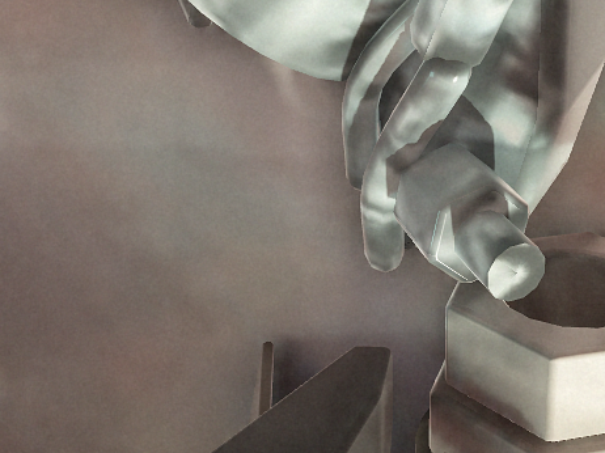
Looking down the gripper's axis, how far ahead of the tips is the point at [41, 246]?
0.029 m
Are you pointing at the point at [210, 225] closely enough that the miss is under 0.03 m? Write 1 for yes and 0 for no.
0
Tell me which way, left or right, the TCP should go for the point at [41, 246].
Left
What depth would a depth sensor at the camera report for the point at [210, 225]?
0.130 m
